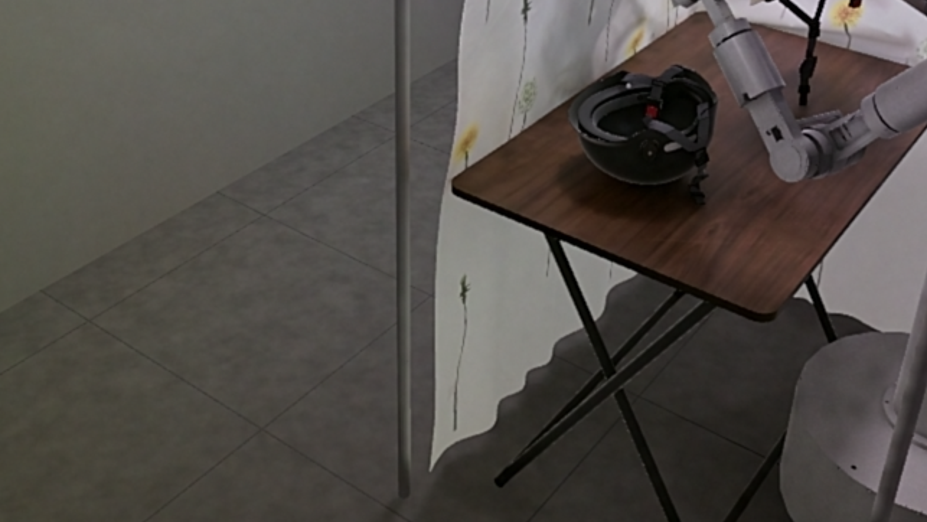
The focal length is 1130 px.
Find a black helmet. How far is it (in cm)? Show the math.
Pixel: (619, 127)
Endpoints: (568, 119), (712, 137)
Span in pixels = sqrt((712 - 568)**2 + (137 - 119)**2) = 145 px
Actual span ~ 24.9 cm
Depth = focal length * actual span / span in pixels = 1130 * 24.9 / 145 = 194.0 cm
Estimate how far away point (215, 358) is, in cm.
266.1
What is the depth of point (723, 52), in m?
1.657
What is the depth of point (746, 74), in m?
1.634
